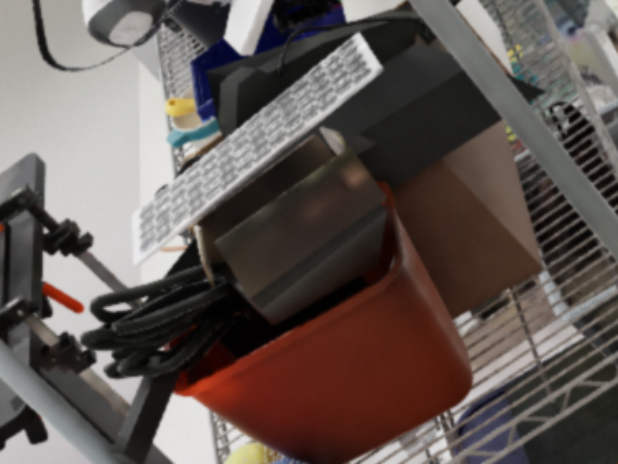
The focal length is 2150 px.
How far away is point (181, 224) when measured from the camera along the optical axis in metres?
2.007

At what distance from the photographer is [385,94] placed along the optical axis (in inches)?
81.76

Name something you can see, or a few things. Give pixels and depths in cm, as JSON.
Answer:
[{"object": "red-orange basket", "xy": [321, 351], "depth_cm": 201.7}, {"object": "patterned panel", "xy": [229, 158], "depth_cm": 209.5}]

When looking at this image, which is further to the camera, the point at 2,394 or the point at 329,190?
the point at 2,394

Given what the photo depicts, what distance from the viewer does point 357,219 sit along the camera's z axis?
1898 millimetres

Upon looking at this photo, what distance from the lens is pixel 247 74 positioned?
2.209 meters

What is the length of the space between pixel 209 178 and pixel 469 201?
262 millimetres

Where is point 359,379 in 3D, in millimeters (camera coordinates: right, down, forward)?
(48, 141, 2057)

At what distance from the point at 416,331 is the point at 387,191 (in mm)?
139

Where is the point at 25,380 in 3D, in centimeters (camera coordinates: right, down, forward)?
(-25.7, 13.5, 193.6)

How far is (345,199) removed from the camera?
74.24 inches

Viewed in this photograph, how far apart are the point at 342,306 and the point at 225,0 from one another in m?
0.674

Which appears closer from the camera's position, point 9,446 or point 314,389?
point 314,389

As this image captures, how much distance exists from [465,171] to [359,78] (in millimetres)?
198

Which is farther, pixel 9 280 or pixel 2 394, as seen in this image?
pixel 9 280

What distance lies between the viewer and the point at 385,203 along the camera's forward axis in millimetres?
2045

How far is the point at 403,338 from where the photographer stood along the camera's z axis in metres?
2.022

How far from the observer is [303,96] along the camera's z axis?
82.56 inches
